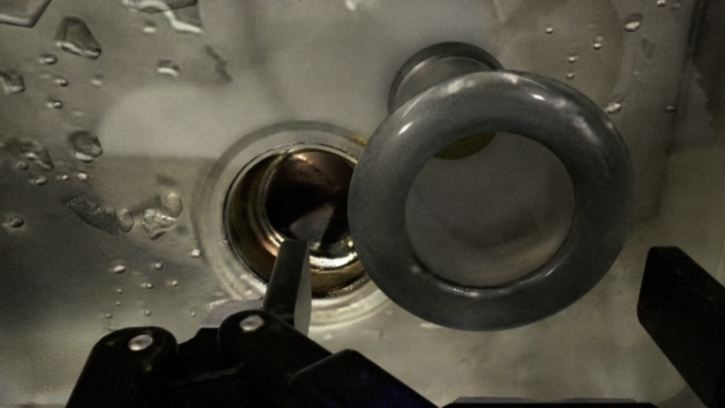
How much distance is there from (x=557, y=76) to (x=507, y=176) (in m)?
0.070

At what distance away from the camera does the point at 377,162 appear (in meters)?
0.177

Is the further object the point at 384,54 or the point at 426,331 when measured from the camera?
the point at 426,331

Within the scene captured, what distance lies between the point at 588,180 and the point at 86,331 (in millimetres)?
299

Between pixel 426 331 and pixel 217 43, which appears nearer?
pixel 217 43

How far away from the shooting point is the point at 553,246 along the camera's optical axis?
0.192 metres

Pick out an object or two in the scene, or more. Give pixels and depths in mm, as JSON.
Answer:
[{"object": "gray cylinder", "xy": [508, 246], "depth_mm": 211}]

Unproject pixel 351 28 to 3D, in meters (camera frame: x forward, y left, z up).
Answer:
(0.288, 0.005, 0.081)

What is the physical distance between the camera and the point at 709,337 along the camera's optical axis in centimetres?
13.0

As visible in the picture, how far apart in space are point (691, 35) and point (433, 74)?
125 millimetres

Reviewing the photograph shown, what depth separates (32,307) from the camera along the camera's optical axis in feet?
1.156

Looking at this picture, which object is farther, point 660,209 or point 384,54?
point 660,209

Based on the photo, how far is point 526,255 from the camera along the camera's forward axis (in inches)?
7.92

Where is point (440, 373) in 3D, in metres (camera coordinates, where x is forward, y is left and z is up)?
(0.360, -0.045, -0.098)

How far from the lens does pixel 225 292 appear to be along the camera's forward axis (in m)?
0.350

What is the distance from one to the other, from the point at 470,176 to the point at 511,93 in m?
0.109

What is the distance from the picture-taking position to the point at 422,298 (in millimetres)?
193

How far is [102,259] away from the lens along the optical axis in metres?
0.341
